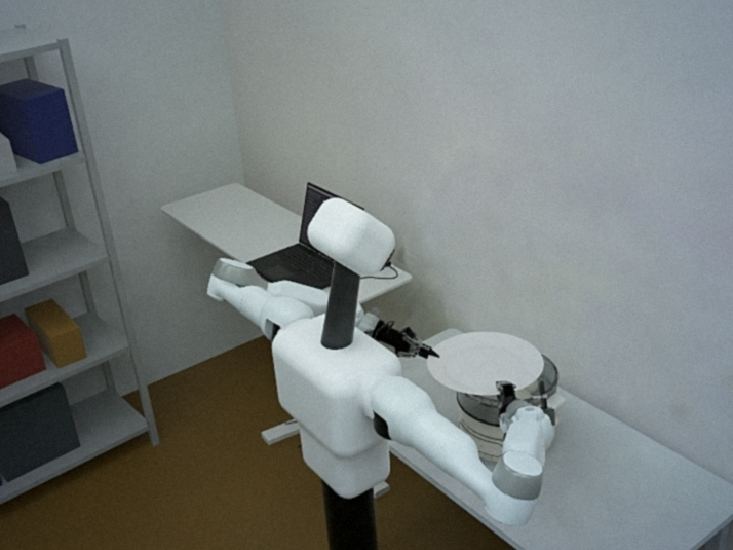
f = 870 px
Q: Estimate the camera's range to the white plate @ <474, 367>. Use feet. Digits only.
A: 7.9
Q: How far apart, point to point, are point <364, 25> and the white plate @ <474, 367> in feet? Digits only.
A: 4.4
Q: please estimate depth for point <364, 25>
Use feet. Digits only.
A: 10.1
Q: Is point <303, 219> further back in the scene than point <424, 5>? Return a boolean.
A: true
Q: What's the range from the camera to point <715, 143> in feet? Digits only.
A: 6.9
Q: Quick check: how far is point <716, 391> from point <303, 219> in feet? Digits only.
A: 5.4
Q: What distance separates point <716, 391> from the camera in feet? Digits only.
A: 7.8
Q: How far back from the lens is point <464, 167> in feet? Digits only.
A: 9.5
